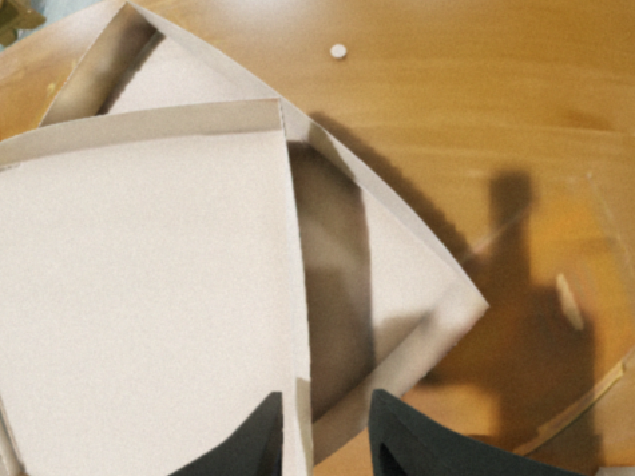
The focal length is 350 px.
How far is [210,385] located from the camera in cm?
9.9

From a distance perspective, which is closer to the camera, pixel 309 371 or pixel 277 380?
pixel 309 371

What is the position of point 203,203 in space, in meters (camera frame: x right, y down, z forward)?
(-0.031, -0.009, 0.094)

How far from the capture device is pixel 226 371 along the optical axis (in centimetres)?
9.9

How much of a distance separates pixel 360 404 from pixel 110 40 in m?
0.156

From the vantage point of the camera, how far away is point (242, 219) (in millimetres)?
95

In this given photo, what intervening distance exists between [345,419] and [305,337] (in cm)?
6.1

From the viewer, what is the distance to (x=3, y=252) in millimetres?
97

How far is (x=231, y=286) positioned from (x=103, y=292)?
0.141ft

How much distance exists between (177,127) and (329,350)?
3.65 inches

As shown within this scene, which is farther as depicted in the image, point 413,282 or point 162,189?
point 413,282

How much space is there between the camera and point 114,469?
0.338 feet

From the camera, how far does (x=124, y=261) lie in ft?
0.313

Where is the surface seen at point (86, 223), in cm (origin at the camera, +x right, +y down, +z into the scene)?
(-7.3, -0.4, 9.5)

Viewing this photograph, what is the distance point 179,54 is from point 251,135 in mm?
53

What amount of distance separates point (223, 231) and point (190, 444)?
0.075 metres

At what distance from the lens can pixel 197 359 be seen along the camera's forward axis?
9.8cm

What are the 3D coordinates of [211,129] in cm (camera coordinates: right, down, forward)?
(-2.8, -2.9, 8.7)

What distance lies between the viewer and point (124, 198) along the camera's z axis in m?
0.095

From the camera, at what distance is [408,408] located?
6.7 cm

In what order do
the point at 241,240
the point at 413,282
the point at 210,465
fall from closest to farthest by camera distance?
1. the point at 210,465
2. the point at 241,240
3. the point at 413,282

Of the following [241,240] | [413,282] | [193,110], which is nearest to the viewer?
[193,110]

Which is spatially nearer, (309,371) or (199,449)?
(309,371)
